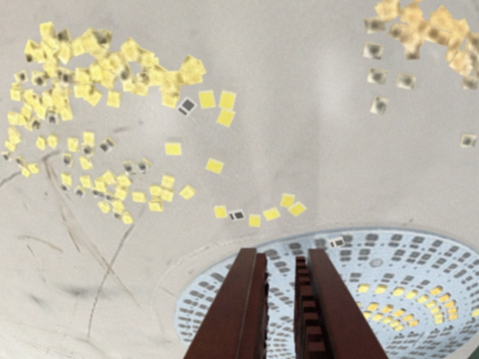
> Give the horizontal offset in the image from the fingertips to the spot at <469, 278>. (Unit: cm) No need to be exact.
7 cm to the right
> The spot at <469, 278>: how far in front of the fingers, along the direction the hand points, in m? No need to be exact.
0.02 m
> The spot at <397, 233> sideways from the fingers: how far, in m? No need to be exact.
0.03 m to the right
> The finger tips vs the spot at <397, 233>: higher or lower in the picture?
lower
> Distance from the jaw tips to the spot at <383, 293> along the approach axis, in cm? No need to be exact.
2 cm
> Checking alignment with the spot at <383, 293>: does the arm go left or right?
right
